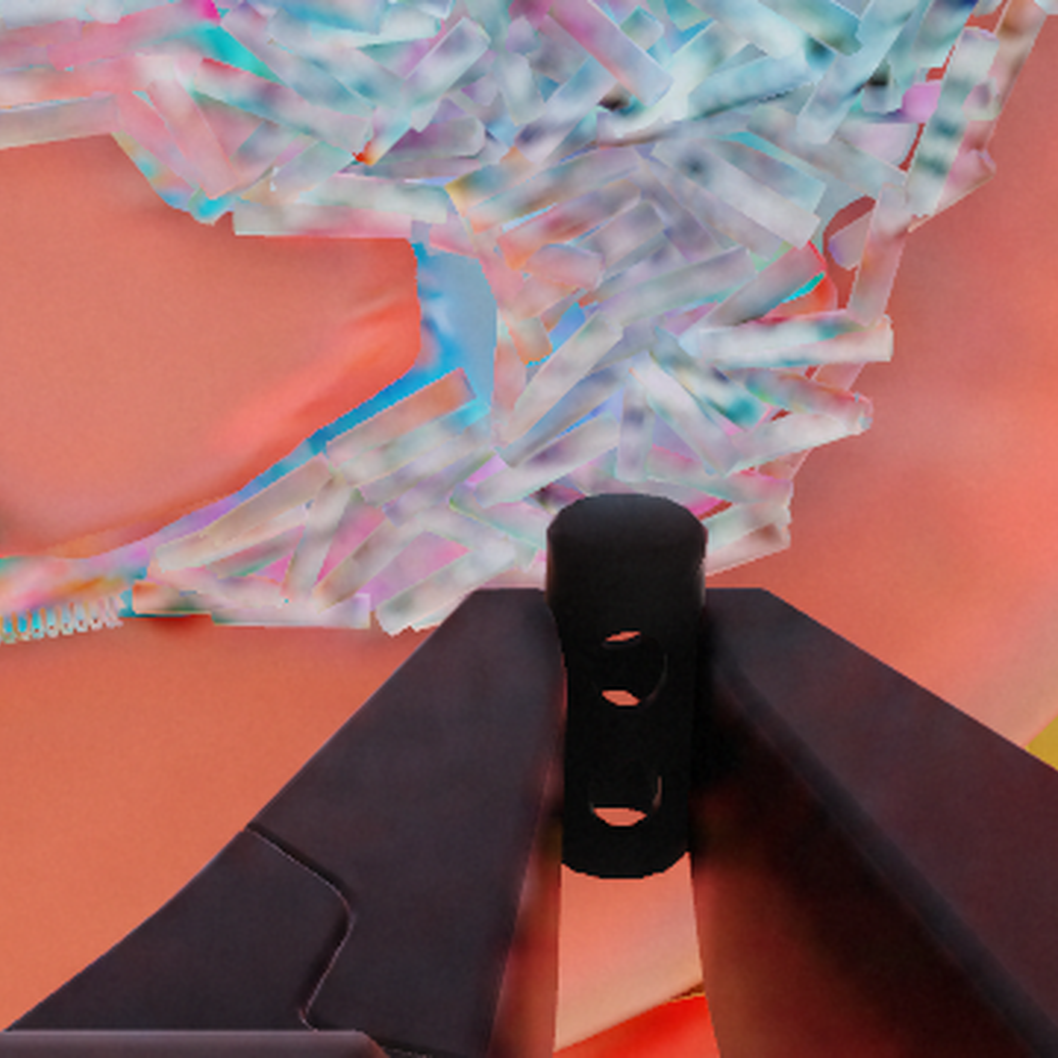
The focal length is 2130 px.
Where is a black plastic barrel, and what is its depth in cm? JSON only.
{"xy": [642, 568], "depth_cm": 10.1}
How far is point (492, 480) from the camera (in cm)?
16.3
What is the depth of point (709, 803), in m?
0.101
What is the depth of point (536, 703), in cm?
9.2
